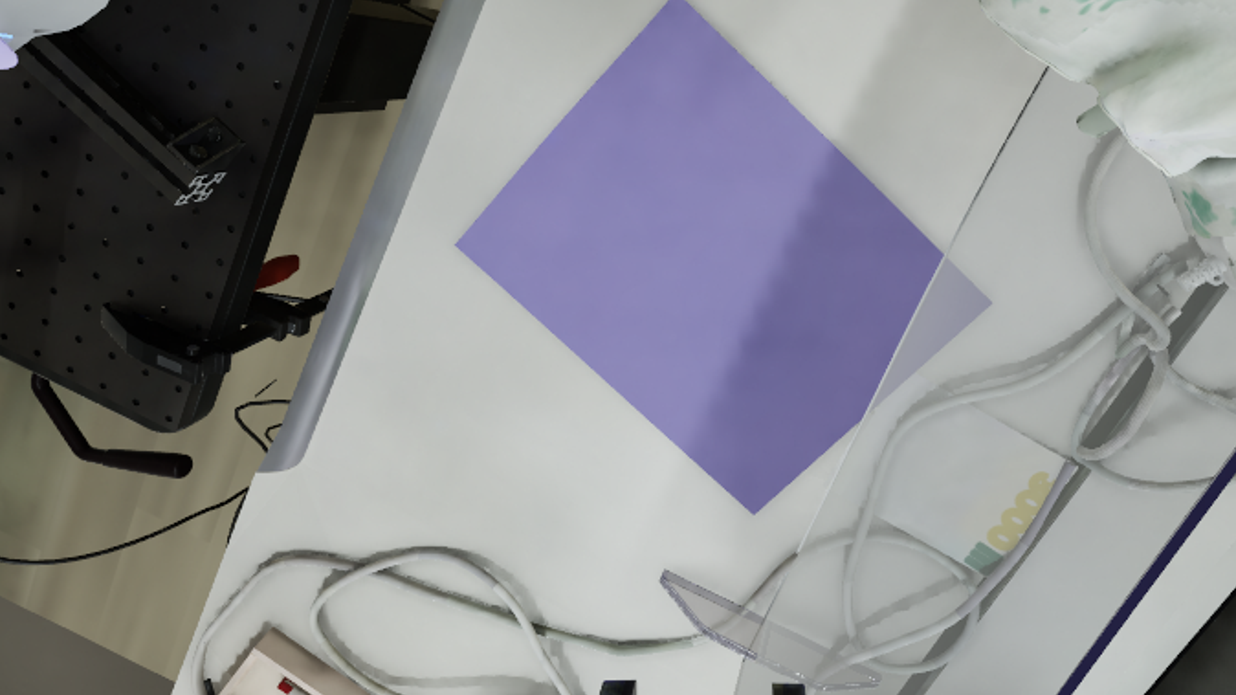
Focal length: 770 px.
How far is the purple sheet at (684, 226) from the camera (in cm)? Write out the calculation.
Real size ~ 31.9 cm
Endpoints: (564, 117), (872, 396)
Size in the image = sqrt((872 - 564)**2 + (396 - 117)**2) = 416 px
Depth = focal length * real size / size in the image = 770 * 31.9 / 416 = 59.0 cm
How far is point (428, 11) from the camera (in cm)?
87.5
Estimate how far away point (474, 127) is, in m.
0.590
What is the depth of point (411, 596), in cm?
70.3
